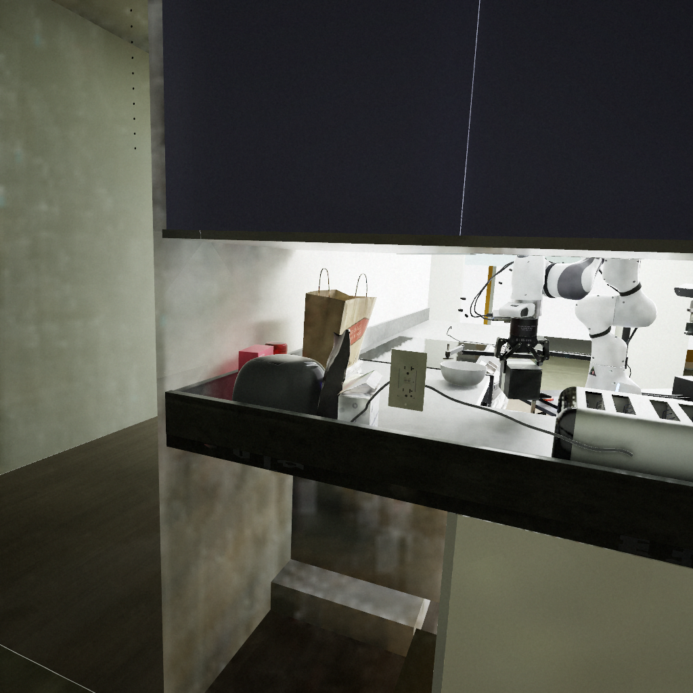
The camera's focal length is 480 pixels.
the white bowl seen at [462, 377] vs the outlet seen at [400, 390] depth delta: 0.78 metres
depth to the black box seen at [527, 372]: 1.32 metres
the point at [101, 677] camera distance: 1.47 metres
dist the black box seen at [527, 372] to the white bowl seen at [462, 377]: 0.39 metres
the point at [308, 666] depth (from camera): 1.55 metres
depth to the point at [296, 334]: 1.75 metres
